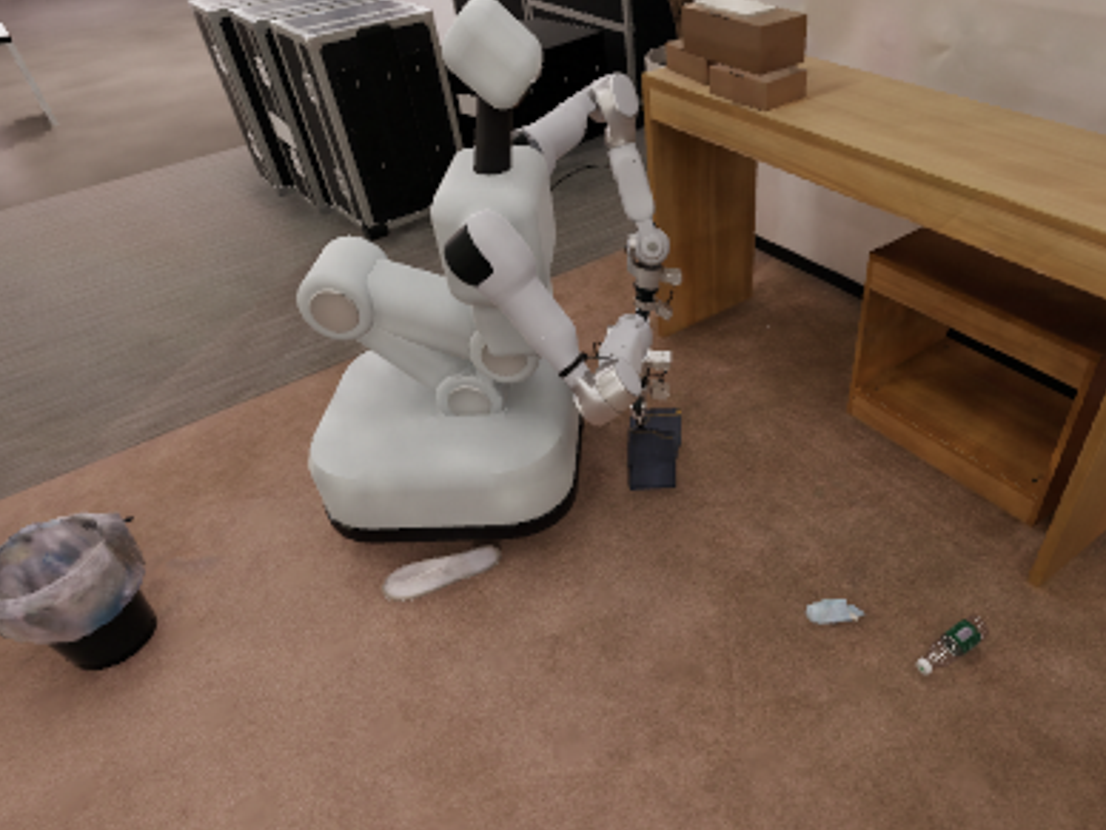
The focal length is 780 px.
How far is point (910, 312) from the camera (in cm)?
208.5
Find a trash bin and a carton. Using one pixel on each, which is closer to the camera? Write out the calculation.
Trash bin: pixel (69, 611), depth ≈ 150.2 cm
Carton: pixel (782, 47), depth ≈ 172.7 cm
Comparison: 150.2 < 172.7
Answer: trash bin
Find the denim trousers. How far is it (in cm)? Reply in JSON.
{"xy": [642, 446], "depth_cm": 204.9}
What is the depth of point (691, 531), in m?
1.883
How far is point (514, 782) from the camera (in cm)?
144.3
